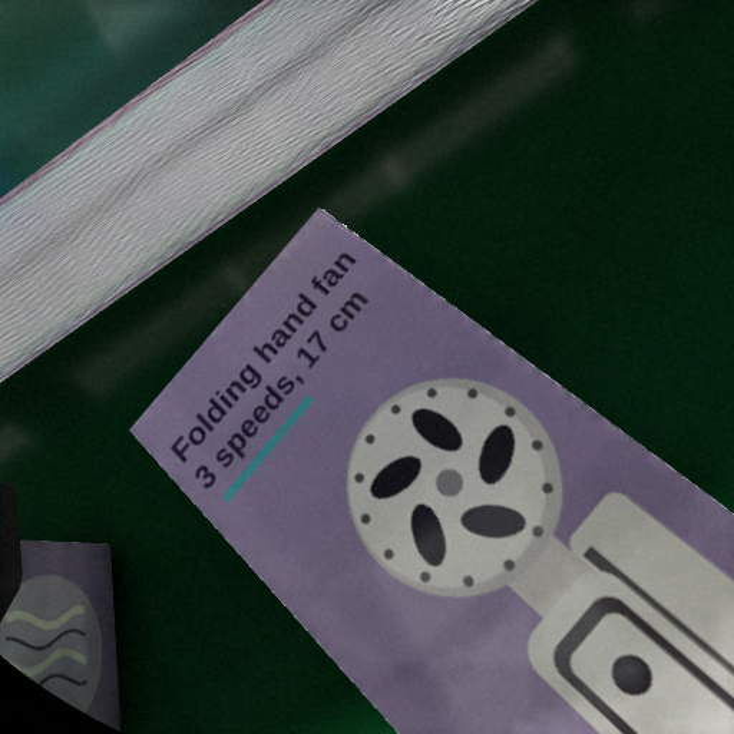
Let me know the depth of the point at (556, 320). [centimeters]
22.5 cm
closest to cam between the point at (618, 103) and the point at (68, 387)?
the point at (618, 103)
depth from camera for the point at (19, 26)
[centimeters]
35.1 cm
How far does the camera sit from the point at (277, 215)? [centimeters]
27.0 cm
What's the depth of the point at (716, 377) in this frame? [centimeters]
20.5 cm
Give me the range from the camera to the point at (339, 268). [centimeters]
17.7 cm
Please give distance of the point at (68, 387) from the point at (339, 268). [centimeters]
15.6 cm
